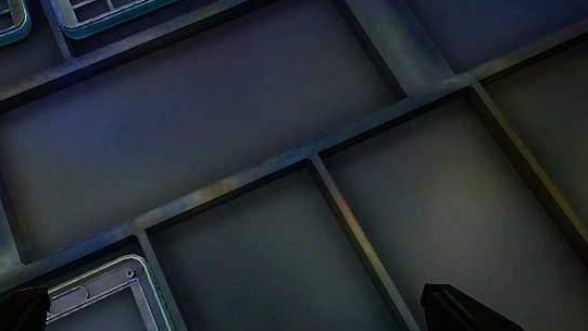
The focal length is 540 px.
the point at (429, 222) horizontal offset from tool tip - right 0.064 m
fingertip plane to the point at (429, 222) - 0.060 m
